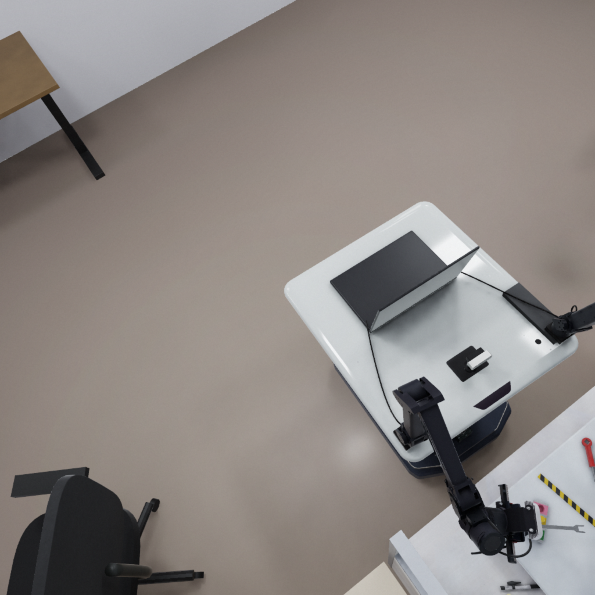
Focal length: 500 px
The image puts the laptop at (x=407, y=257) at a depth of six feet.
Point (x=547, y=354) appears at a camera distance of five feet.
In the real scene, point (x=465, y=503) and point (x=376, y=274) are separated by three feet, point to point.
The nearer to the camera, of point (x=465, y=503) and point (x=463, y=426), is point (x=465, y=503).
